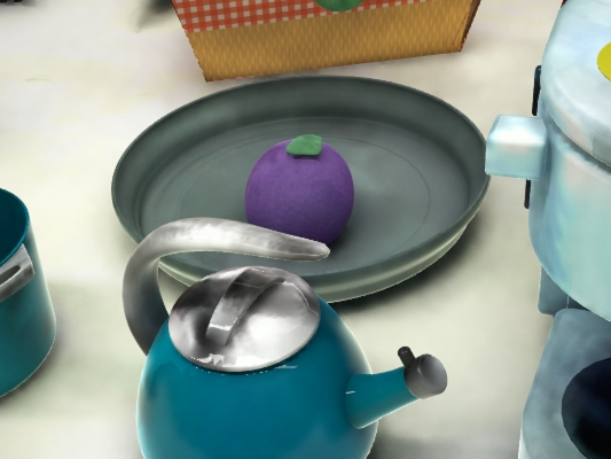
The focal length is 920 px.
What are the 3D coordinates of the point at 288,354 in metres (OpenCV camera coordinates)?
(-0.008, 0.055, 0.405)

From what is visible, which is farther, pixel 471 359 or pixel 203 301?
pixel 471 359

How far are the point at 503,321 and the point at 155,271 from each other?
0.21m

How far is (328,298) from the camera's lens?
1.754 feet

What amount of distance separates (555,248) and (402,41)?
0.50 meters

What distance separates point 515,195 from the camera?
0.63 meters

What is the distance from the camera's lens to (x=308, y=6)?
75.7 centimetres

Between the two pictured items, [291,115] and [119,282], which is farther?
[291,115]

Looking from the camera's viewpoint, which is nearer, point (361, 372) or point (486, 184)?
point (361, 372)

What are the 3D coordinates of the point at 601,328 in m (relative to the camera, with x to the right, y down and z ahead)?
(0.145, 0.049, 0.454)

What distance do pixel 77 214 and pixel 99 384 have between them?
0.18 metres

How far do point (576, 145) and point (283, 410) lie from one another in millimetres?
176

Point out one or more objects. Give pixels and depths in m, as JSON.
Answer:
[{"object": "kettle lid", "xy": [230, 321], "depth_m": 0.410}, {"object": "teal kettle", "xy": [290, 396], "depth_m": 0.406}]

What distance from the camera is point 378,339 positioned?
20.58 inches

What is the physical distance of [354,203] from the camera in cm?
62.4

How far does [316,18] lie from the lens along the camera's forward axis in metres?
0.77

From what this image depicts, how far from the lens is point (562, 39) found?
0.34 metres

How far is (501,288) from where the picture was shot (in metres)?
0.55
